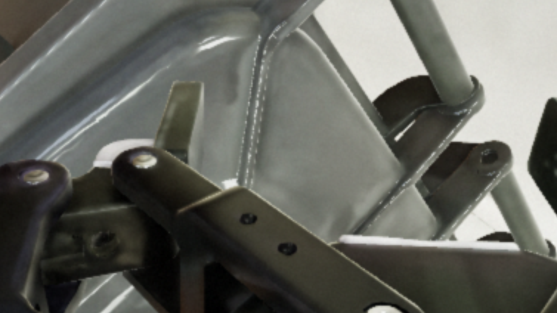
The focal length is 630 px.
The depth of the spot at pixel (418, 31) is 382 millimeters.
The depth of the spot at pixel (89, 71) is 326 millimeters.
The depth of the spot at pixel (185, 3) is 333 millimeters.
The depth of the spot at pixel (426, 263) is 98 millimeters.
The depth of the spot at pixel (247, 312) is 86 millimeters.
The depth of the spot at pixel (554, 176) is 153 millimeters.
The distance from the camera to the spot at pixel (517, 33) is 852 millimeters.
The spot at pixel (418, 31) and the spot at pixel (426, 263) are 304 millimeters apart.
